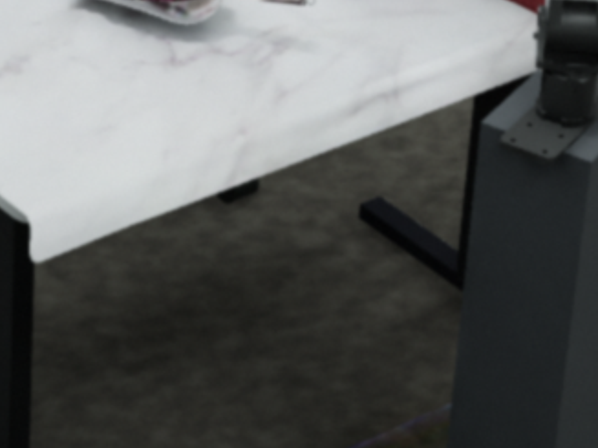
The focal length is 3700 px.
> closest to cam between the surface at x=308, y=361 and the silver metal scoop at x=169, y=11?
the silver metal scoop at x=169, y=11
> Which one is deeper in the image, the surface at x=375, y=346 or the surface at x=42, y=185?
the surface at x=375, y=346
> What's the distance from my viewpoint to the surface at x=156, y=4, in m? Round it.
4.2m
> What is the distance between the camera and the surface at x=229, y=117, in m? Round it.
4.1m
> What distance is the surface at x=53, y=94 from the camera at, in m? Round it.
4.1m
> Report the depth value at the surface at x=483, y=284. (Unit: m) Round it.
4.3m
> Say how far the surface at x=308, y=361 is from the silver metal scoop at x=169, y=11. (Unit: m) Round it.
0.9m
